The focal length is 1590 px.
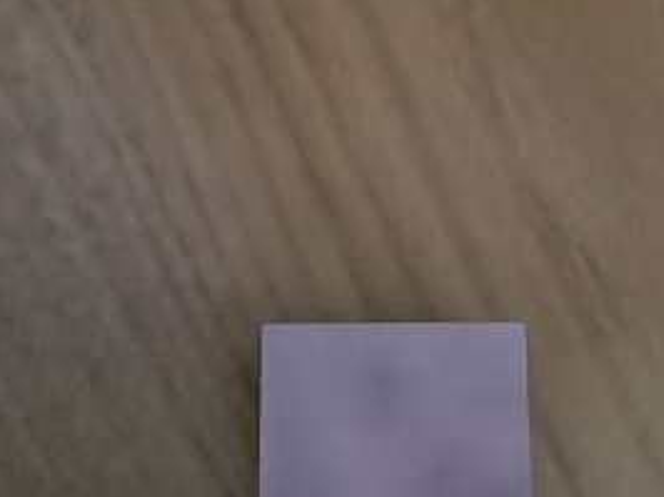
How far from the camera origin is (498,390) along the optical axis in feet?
0.618

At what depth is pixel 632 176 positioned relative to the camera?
23.1cm

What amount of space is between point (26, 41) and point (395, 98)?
0.185ft

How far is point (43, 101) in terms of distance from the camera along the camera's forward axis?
0.237 meters

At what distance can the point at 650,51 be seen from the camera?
9.32 inches

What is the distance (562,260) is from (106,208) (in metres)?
0.066

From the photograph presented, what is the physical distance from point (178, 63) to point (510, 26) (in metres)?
0.050

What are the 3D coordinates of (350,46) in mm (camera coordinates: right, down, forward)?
(3, -30, 238)

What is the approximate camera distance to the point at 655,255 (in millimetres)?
227

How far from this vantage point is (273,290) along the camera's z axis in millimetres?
227

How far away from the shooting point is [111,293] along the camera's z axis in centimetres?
22.7

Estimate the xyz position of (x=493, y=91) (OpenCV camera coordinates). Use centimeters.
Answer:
(2.4, -2.3, 23.5)

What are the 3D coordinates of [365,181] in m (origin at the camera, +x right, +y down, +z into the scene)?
(0.005, -0.010, 0.232)

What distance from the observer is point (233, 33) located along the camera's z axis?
0.239 metres

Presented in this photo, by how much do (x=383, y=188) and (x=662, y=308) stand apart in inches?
1.71

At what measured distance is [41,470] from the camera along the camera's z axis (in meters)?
0.220
